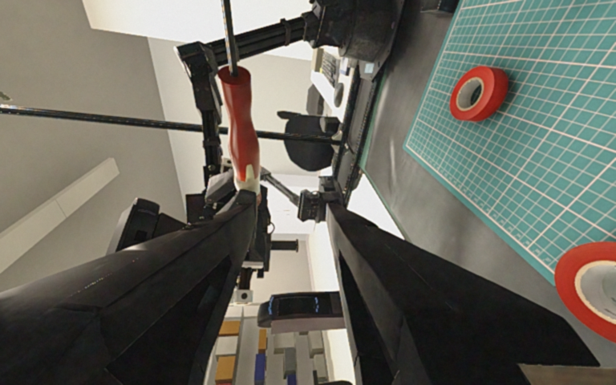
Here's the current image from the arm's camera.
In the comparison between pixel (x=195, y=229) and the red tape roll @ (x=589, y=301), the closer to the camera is pixel (x=195, y=229).
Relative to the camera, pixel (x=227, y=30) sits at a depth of 0.079 m.
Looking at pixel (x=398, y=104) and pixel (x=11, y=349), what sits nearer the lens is pixel (x=11, y=349).
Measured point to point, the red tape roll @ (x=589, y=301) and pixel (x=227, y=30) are 0.255 m apart.
